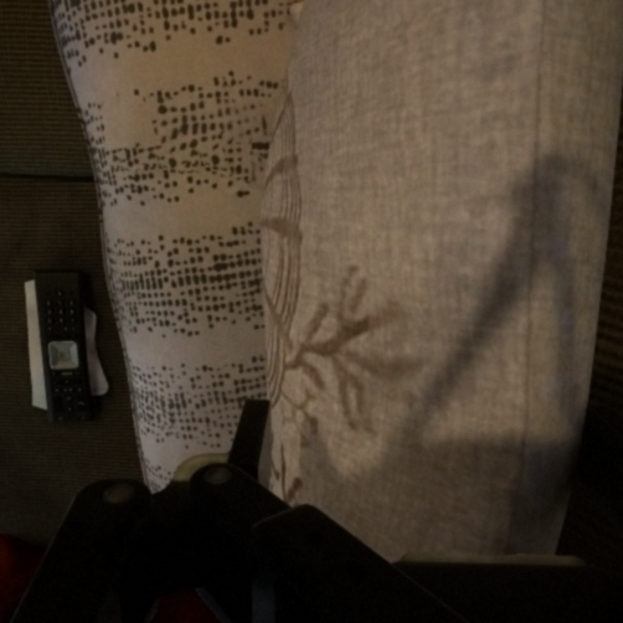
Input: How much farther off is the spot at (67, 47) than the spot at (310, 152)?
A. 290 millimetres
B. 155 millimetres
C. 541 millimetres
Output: A. 290 millimetres
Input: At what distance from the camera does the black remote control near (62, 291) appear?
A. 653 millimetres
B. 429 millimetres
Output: A. 653 millimetres
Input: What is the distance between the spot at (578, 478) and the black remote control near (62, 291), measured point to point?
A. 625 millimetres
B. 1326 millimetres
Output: A. 625 millimetres
